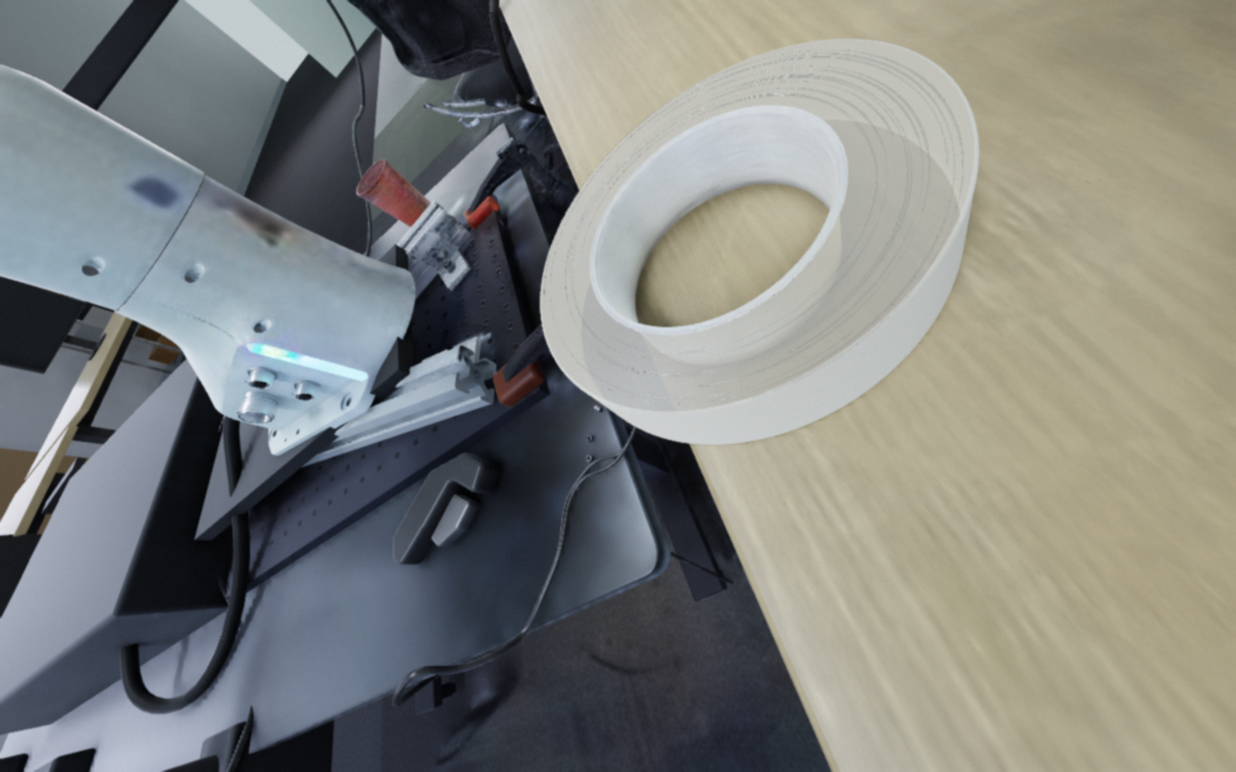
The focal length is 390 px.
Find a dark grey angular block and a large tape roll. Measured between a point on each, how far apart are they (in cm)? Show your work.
Dark grey angular block: pixel (445, 498), depth: about 30.1 cm
Large tape roll: pixel (903, 176), depth: about 9.2 cm
Difference in the image plane: about 24.5 cm
Depth difference = 30.1 - 9.2 = 20.9 cm
Distance = sqrt(difference in the image plane^2 + depth difference^2) = sqrt(24.5^2 + 20.9^2) = 32.2 cm
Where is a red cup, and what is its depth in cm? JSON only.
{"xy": [393, 185], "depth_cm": 44.4}
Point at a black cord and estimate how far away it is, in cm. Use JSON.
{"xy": [513, 79], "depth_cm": 41.1}
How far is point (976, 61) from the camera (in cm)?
12.3
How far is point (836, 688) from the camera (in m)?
0.090
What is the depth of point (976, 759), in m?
0.077
